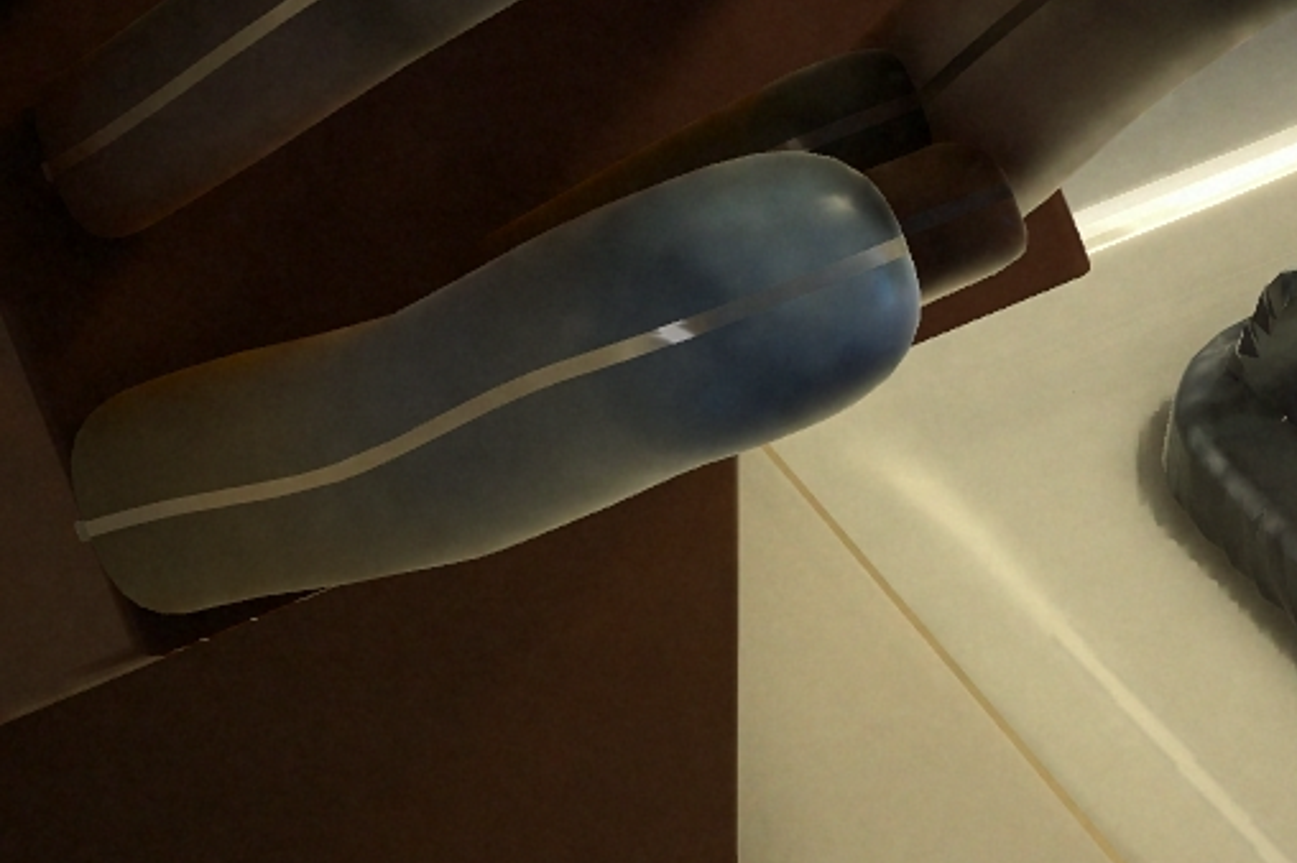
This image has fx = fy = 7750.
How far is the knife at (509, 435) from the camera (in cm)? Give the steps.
Physical size ≈ 2.1 cm
Opposite edges: (451, 283), (546, 530)
Size in pixels = sqrt((546 - 451)^2 + (530 - 283)^2) = 265 px
Depth = focal length * physical size / size in pixels = 7750 * 2.1 / 265 = 61.4 cm
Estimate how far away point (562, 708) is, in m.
0.834
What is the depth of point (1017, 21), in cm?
61.6
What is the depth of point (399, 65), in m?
0.624
